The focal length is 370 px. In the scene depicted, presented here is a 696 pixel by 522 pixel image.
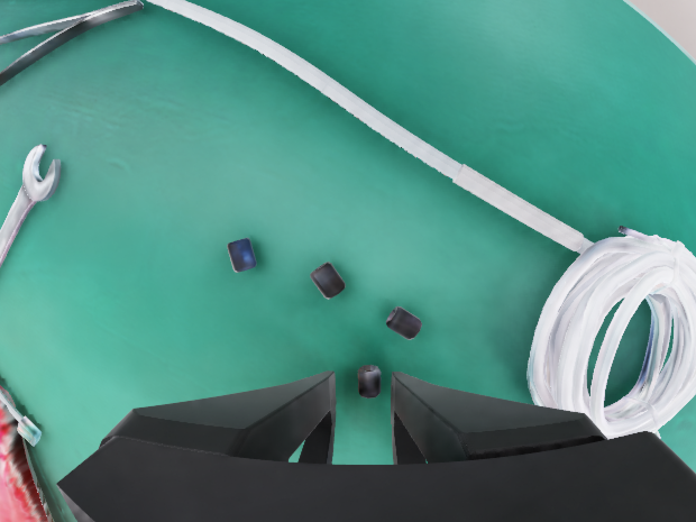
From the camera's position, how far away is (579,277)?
92mm

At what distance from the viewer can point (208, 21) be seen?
0.09 meters

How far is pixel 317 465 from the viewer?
0.105ft

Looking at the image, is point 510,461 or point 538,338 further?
point 538,338

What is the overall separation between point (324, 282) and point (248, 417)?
6.2cm

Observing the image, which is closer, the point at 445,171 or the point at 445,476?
the point at 445,476

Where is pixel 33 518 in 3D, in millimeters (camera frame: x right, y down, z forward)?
(-185, 142, 119)

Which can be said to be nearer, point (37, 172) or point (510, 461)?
point (510, 461)

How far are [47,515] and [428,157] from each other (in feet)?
0.88

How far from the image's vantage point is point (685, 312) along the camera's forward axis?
0.275 ft

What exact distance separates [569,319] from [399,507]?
0.277 ft

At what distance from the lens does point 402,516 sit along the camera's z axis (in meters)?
0.03

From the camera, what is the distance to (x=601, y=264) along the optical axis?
0.09 m

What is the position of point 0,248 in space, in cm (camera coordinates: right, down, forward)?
(-15.4, -0.8, 11.2)

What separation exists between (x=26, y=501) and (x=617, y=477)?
252mm

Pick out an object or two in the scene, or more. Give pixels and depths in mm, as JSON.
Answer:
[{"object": "silver wrench", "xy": [47, 186], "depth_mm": 106}, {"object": "white coiled cable", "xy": [693, 303], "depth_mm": 79}, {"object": "loose black sleeve", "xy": [369, 387], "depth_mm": 108}, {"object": "metal tweezers", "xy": [73, 23], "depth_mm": 94}]

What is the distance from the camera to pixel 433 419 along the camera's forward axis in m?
0.05

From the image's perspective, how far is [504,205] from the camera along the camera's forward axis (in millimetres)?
97
